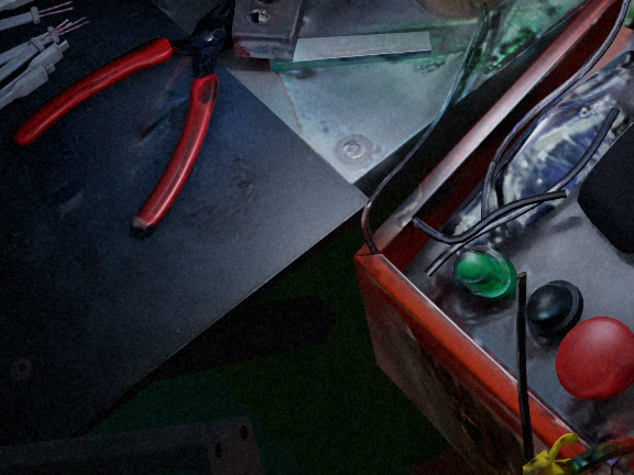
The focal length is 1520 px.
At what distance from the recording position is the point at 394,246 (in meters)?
0.84

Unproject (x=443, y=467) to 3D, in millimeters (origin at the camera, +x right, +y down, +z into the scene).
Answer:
(99, 182, 1202)

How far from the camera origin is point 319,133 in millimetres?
840

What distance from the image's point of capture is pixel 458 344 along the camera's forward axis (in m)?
0.80

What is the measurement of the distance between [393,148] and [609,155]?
0.12 metres

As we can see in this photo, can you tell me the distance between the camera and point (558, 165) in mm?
834

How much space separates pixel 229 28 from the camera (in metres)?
0.88

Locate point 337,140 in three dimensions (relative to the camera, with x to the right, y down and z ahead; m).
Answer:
(0.011, -0.053, 0.837)

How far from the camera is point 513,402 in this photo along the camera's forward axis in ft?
2.56

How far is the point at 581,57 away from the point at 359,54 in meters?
0.12

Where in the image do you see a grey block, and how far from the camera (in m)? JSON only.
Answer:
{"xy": [250, 33], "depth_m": 0.838}

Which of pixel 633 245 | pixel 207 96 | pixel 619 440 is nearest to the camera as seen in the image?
pixel 619 440

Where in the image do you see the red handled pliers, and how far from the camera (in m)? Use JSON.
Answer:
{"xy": [198, 114], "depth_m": 0.844}

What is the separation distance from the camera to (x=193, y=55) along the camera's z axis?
0.88 meters

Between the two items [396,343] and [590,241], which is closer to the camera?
[590,241]

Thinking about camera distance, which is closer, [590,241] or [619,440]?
[619,440]

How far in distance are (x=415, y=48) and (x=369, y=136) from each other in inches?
2.36

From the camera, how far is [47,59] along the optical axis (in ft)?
2.88

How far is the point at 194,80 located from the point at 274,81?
0.149 feet
